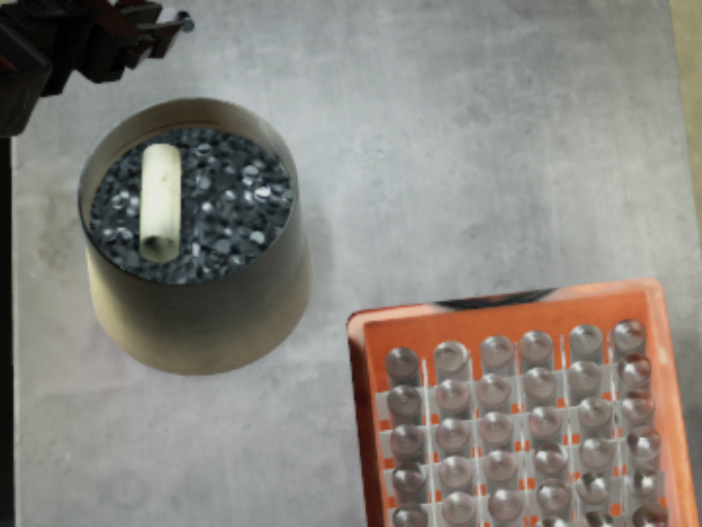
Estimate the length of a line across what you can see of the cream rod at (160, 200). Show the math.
True span: about 11.9 cm
Edge pixels: (160, 143), (160, 262)
Span in the image = 262 - 143 = 119 px
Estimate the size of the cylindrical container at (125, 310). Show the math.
True span: about 27.2 cm
Edge pixels: (172, 99), (218, 372)
Span in the image = sqrt((218 - 172)^2 + (372 - 99)^2) = 277 px
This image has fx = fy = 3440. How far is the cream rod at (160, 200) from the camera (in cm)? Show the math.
Distance = focal length * true span / span in the image = 3440 * 11.9 / 119 = 344.0 cm
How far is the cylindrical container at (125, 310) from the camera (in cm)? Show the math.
Distance = focal length * true span / span in the image = 3440 * 27.2 / 277 = 337.8 cm
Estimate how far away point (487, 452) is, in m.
3.312
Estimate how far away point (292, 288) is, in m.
3.391
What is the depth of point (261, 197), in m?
3.366
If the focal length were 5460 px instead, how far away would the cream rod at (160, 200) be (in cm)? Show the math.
Distance = focal length * true span / span in the image = 5460 * 11.9 / 119 = 546.0 cm
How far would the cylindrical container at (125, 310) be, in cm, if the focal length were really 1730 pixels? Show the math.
Distance = focal length * true span / span in the image = 1730 * 27.2 / 277 = 169.9 cm
